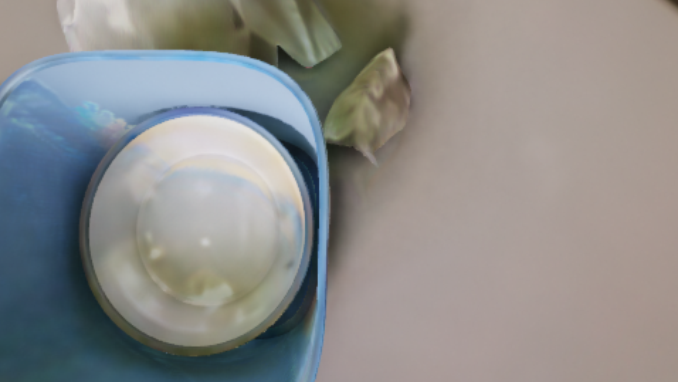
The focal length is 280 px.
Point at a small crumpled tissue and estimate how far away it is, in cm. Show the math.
Location: (370, 101)
Edges: (348, 146), (398, 66)
Span in pixels = √((398 − 348)² + (146 − 66)²) = 94 px
True span ≈ 4.3 cm
Depth = focal length × true span ÷ span in pixels = 280 × 4.3 ÷ 94 = 12.8 cm
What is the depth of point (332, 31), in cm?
14.4
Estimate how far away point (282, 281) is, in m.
0.117
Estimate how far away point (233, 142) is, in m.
0.125
